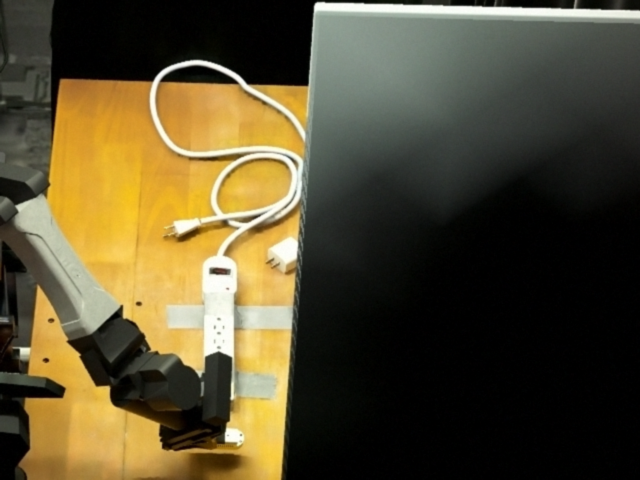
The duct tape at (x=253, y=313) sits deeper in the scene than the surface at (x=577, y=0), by 92 centimeters.
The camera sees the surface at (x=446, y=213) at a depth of 176 centimeters.
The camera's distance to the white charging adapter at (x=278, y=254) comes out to 311 centimeters.
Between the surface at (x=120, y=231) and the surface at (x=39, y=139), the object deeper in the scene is the surface at (x=39, y=139).
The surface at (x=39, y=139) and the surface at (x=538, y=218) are 280 centimeters apart.
